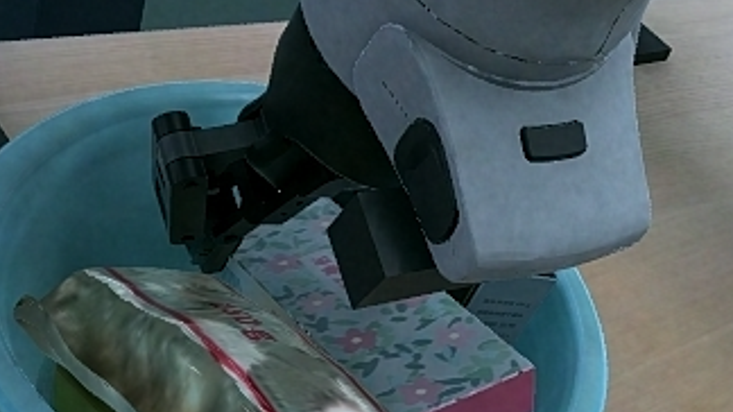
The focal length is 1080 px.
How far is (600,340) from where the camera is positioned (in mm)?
420

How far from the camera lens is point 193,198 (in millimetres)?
374

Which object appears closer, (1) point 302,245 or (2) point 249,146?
(2) point 249,146

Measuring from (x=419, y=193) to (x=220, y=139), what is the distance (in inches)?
3.86

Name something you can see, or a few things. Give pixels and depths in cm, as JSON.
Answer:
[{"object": "gold snack packet", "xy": [116, 333], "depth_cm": 37.3}]

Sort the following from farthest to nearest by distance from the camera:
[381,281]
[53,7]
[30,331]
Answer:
[53,7] → [30,331] → [381,281]

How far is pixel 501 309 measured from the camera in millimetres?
416

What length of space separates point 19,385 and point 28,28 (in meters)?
0.532

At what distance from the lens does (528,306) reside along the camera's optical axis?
0.420 meters

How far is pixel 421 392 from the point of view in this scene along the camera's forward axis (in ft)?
1.142

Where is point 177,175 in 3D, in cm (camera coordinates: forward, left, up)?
(35.8, 5.9, 0.9)

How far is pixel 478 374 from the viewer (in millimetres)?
354

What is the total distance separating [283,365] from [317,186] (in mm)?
70

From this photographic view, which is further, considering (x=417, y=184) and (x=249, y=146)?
(x=249, y=146)

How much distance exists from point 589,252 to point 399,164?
0.188ft

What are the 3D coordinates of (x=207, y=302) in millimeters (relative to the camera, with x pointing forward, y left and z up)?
(382, 53, -33)

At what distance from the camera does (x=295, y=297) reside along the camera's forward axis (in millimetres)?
408

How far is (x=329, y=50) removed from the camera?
0.305m
